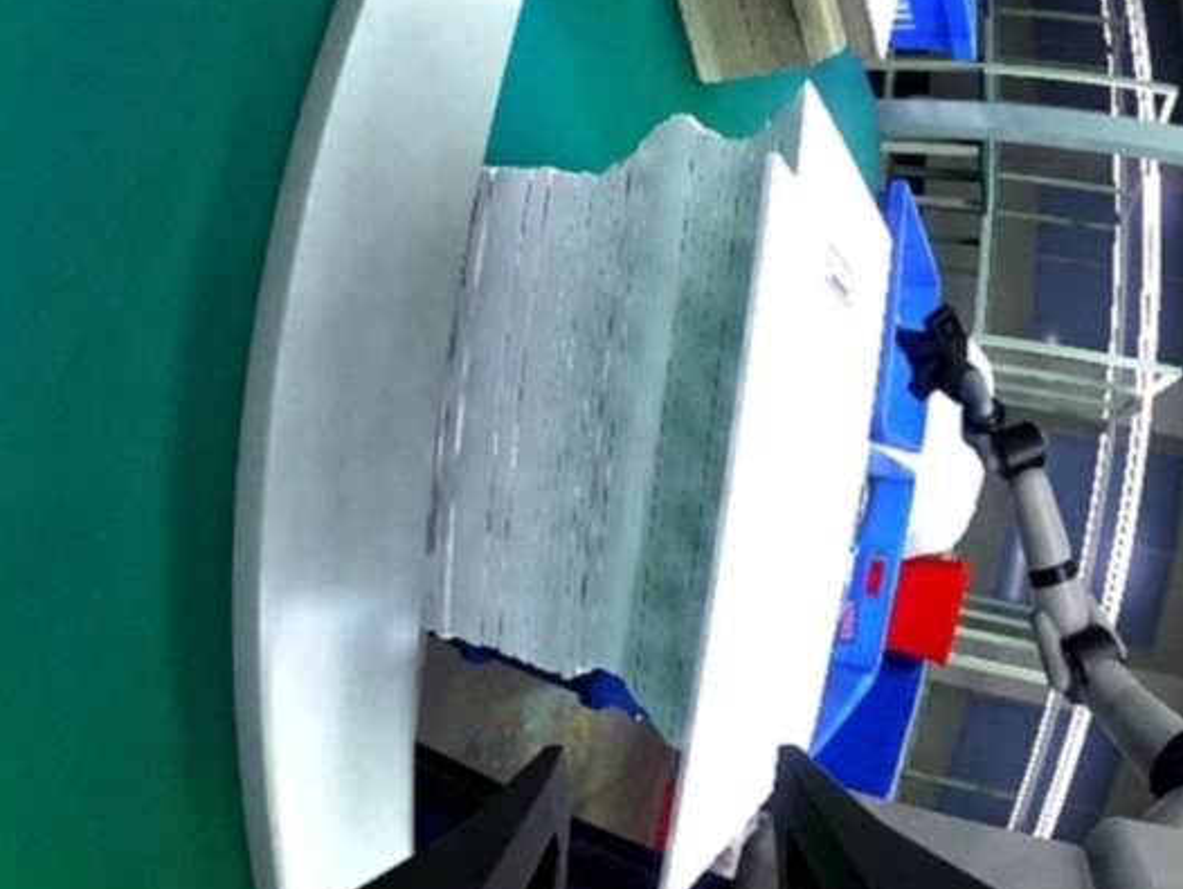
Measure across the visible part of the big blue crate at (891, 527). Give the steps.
True size ~ 43.8 cm
Edge pixels: (838, 728), (895, 459)
Size in pixels = sqrt((895 - 838)**2 + (728 - 459)**2) = 275 px
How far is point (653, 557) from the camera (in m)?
0.176
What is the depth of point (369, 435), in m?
0.171
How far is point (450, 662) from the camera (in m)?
1.362
